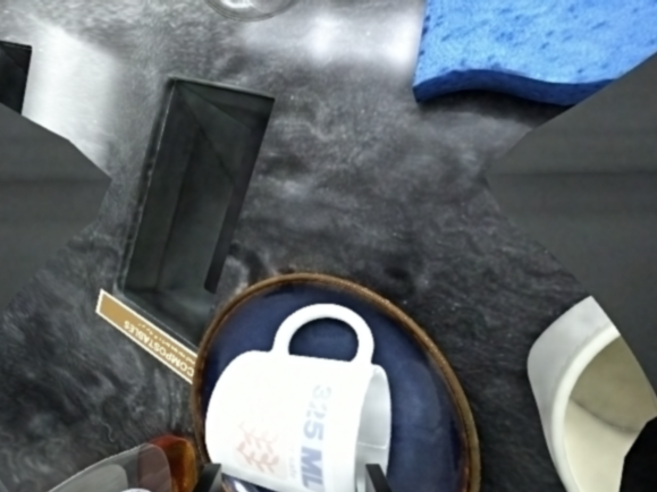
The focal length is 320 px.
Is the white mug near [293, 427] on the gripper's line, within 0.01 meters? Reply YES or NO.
NO

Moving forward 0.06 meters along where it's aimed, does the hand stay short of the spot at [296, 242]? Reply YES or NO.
YES

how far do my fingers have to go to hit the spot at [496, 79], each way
right: 0.117 meters, up: 0.216 meters and forward: 0.007 meters

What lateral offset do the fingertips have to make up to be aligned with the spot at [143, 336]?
left: 0.172 meters

